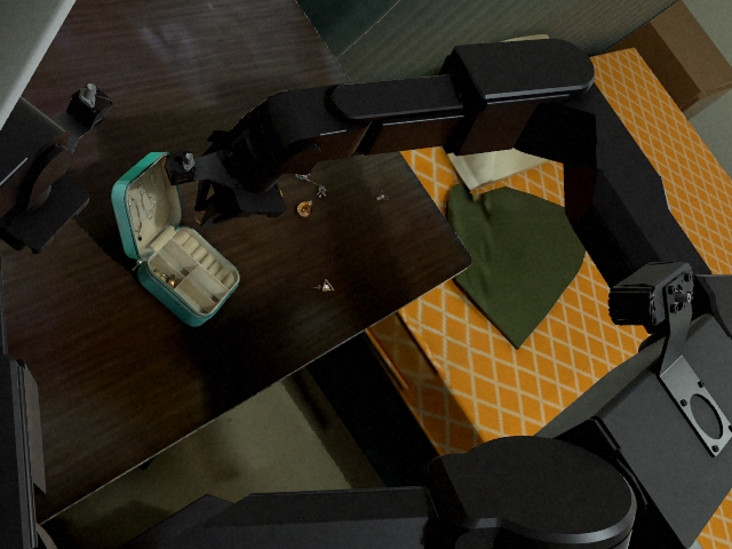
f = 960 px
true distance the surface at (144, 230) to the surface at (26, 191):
398 millimetres.
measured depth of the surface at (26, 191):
684 millimetres.
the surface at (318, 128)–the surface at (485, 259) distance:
1074 millimetres.
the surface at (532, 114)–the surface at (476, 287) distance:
881 millimetres.
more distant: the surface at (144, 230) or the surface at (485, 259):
The surface at (485, 259).
